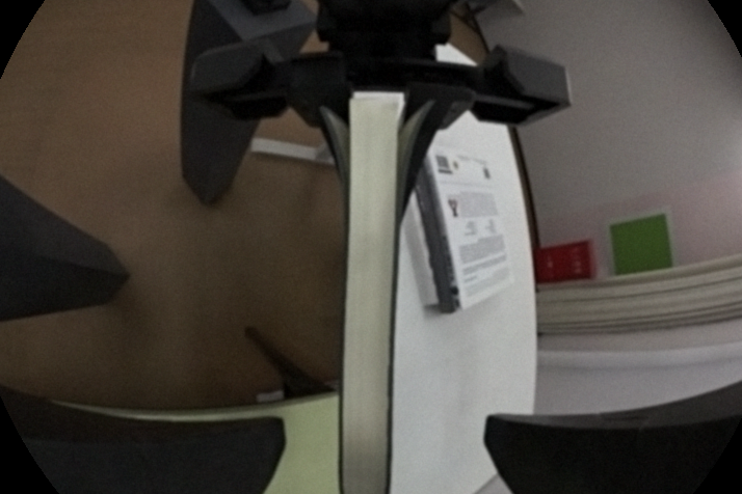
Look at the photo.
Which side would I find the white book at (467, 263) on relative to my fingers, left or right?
right
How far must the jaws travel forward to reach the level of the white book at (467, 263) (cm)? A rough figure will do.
approx. 33 cm
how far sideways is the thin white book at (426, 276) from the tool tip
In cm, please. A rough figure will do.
right by 7 cm
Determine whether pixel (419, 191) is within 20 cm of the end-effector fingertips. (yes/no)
no
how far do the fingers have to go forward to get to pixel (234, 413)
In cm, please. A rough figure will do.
approx. 17 cm
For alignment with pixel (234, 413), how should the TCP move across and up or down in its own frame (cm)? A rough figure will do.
left by 15 cm and down by 10 cm
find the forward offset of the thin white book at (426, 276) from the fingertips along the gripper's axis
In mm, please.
approx. 339 mm
